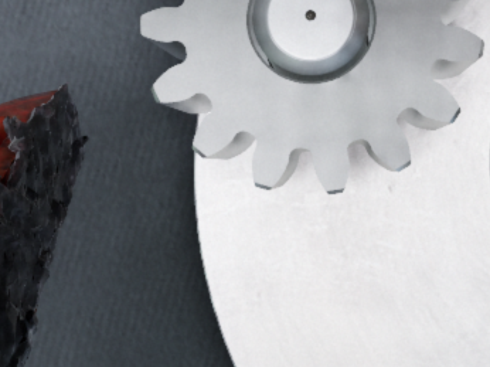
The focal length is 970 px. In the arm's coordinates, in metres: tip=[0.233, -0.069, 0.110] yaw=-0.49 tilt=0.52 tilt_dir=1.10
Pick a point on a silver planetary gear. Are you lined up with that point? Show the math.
Silver planetary gear: at (312, 122)
Where the gripper would land: (350, 158)
Gap right in the image ≈ -0.005 m
Gap up in the image ≈ 0.004 m
Image right, in the arm's axes = (cos(yaw), sin(yaw)) = (cos(-0.49), sin(-0.49)) = (0.882, -0.471)
Image up, in the arm's axes = (-sin(yaw), cos(yaw)) = (0.471, 0.882)
Move = gap right · image right + gap up · image up = -0.005 · (0.882, -0.471) + 0.004 · (0.471, 0.882) = (-0.003, 0.006) m
Target = tip + move = (0.233, -0.069) + (-0.003, 0.006) = (0.230, -0.063) m
Length of the move = √((-0.003)² + 0.006²) = 0.007 m
Lined up (within 0.02 m)? 0.007 < 0.02, so yes
